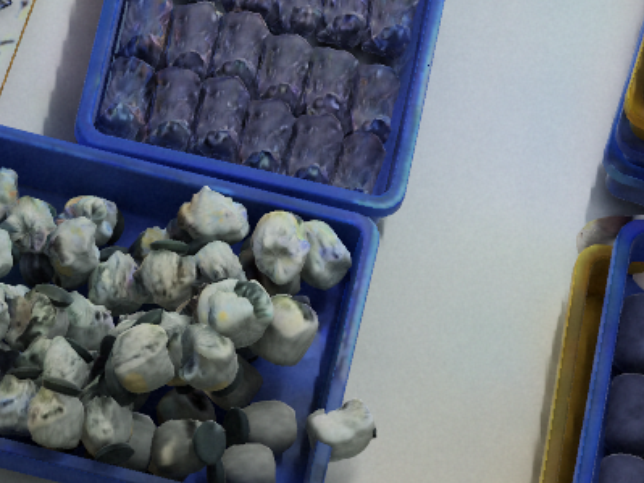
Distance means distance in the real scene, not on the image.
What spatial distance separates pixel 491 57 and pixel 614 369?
293 mm

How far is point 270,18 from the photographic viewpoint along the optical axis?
12.383 ft

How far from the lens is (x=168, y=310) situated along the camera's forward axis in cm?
366.8

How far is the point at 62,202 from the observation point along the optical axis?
3.695 meters

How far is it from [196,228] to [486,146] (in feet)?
0.863

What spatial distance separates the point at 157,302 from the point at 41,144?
148 mm

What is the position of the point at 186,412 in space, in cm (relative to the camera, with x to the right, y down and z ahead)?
(-9.8, 12.4, 359.4)

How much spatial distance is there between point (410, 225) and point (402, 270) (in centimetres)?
3.9

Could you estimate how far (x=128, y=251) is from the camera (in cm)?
366.2

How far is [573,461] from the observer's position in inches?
143.99

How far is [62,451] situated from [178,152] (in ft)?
0.798

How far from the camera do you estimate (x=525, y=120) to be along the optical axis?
3.779 m

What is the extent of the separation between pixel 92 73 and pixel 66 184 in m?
0.085

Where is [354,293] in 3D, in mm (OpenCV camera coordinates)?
(24, 38, 3626)

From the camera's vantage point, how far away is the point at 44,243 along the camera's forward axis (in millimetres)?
3643

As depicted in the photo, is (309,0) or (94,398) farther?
(309,0)

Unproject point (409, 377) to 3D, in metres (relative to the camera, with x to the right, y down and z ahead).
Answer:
(0.065, 0.101, 3.674)

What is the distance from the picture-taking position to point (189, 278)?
3.606 m

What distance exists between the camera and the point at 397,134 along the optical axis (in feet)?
12.229
